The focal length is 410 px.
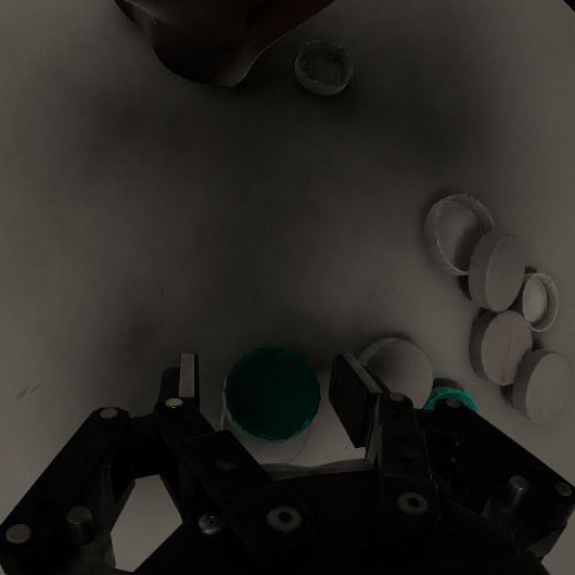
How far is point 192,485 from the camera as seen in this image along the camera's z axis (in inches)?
3.73

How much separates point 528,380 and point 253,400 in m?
0.144

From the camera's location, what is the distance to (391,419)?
0.114 metres

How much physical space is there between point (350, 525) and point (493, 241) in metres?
0.157

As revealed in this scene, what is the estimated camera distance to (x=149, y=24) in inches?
6.27

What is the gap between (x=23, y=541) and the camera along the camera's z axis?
5.3cm

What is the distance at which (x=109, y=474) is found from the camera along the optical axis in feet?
0.290

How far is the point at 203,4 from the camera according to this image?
4.82 inches

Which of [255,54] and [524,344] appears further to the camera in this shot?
[524,344]

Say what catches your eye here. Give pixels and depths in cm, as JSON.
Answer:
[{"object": "white disc", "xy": [551, 378], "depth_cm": 19.3}]

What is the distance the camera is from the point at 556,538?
79 millimetres

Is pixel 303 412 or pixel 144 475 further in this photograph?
pixel 303 412

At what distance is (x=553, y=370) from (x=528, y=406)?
0.082 ft

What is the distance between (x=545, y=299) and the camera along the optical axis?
21.7 centimetres

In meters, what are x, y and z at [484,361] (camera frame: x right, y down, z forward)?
(0.103, 0.035, 0.196)

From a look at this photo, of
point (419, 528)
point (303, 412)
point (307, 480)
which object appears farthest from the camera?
point (303, 412)

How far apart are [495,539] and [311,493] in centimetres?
4.3

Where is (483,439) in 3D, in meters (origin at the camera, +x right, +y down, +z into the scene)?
(0.058, 0.041, 0.105)
